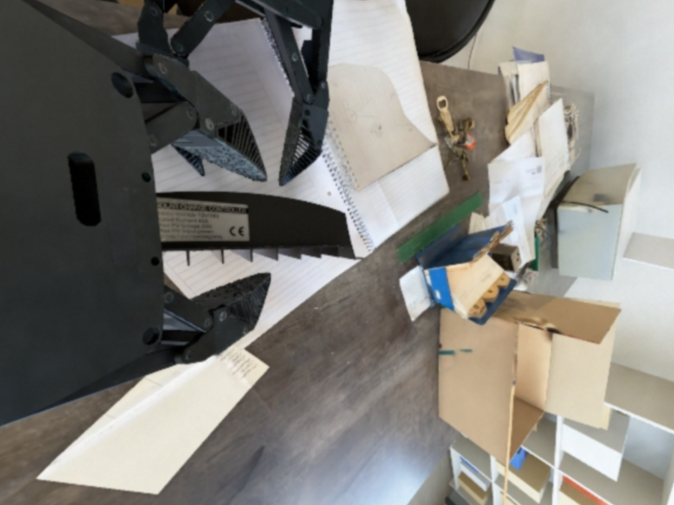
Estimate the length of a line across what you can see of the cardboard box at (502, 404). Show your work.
Actual span ≈ 36.1 cm
Edges: (438, 396), (600, 417)
Apparent span = √((600 - 438)² + (417 - 396)²) = 163 px
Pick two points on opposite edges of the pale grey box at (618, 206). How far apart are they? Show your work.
Actual span ≈ 37.2 cm
Edges: (615, 165), (623, 258)
Apparent span = √((623 - 615)² + (258 - 165)²) = 93 px
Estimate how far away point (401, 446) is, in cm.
49.6
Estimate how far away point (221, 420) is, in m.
0.274
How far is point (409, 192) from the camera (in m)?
0.404
